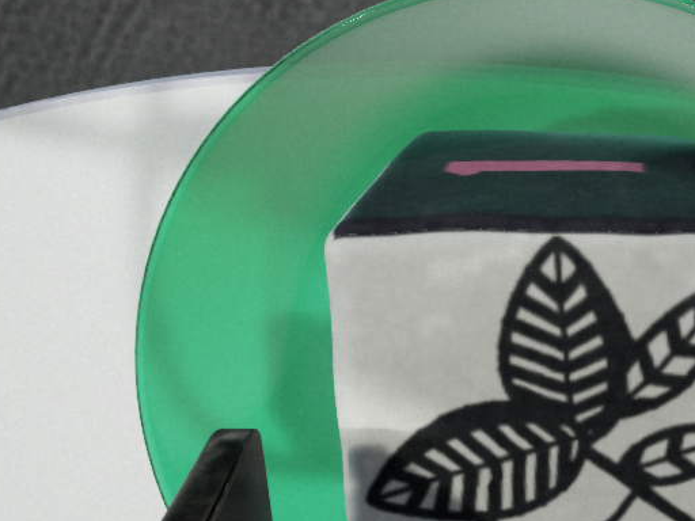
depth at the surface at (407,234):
16.5 cm.
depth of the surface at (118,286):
29.2 cm.
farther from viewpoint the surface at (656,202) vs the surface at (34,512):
The surface at (34,512).
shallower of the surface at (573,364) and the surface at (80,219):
The surface at (573,364).
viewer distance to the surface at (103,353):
29.8 cm.
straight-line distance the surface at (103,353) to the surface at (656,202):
18.1 cm.
